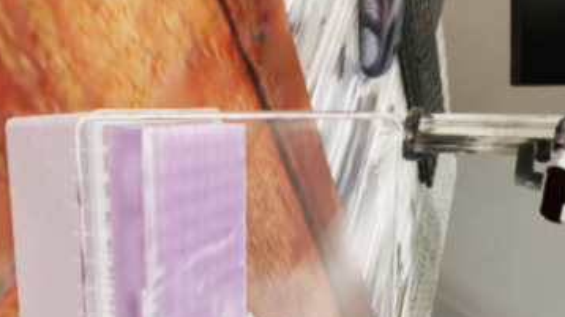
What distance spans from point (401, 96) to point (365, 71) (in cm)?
18.5

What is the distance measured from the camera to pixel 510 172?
1248mm

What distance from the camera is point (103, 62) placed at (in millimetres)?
255

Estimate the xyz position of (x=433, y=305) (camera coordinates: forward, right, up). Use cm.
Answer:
(111.1, 26.5, -26.1)

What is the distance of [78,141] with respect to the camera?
6.54 inches

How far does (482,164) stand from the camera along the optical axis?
1.278 meters

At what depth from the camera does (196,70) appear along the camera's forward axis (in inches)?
12.70

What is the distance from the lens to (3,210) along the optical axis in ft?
0.682

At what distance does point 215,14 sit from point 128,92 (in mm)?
87

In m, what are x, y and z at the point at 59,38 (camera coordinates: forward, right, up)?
(0.232, -0.082, 0.043)

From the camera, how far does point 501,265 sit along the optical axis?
1.126 meters

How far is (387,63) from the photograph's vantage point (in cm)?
59.5

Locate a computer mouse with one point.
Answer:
(374, 29)
